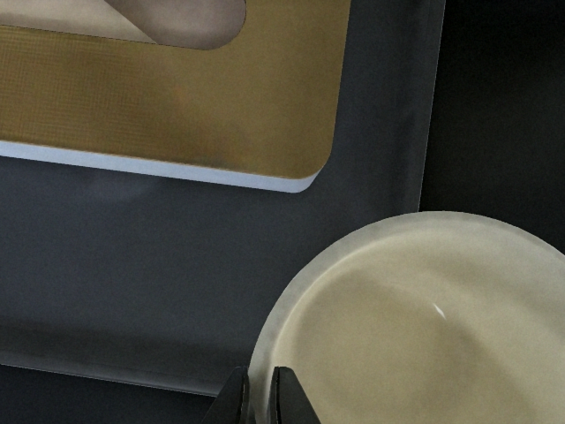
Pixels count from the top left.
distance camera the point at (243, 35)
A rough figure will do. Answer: 16cm
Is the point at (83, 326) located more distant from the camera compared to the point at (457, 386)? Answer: yes
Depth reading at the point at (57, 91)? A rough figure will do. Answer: 16cm
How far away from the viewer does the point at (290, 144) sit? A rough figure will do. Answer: 16cm
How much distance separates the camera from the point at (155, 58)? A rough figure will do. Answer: 16cm
